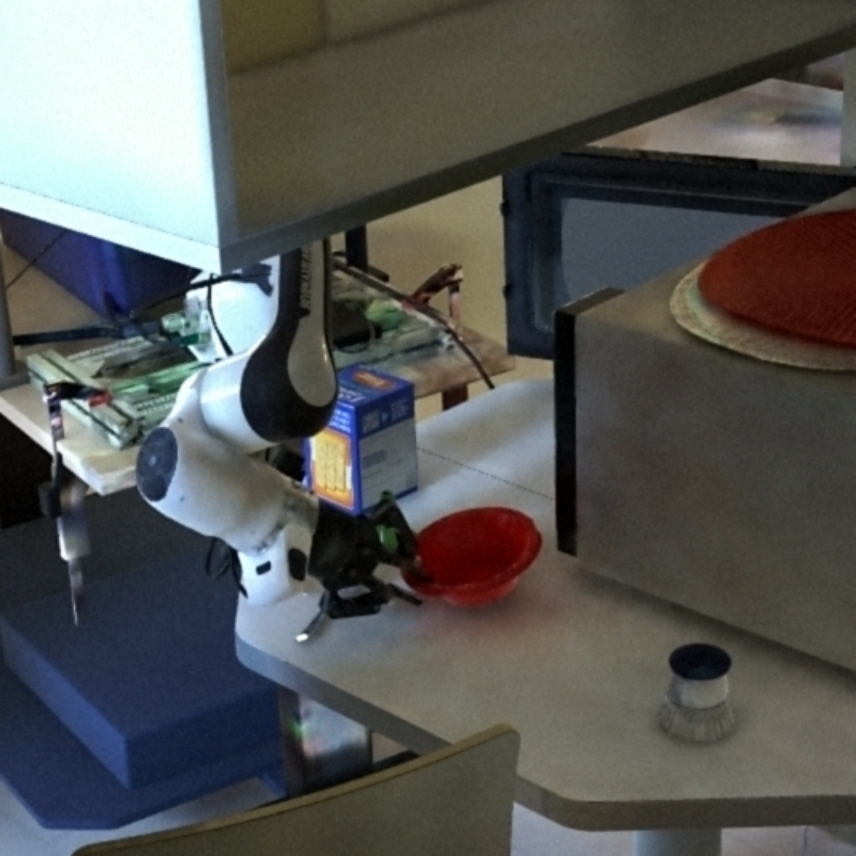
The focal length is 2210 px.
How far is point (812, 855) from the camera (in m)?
3.019
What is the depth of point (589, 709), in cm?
210.6
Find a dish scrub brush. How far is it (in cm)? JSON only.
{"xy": [696, 698], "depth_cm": 202.8}
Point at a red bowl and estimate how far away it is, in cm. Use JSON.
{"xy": [472, 556], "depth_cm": 235.4}
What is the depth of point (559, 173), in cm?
269.8
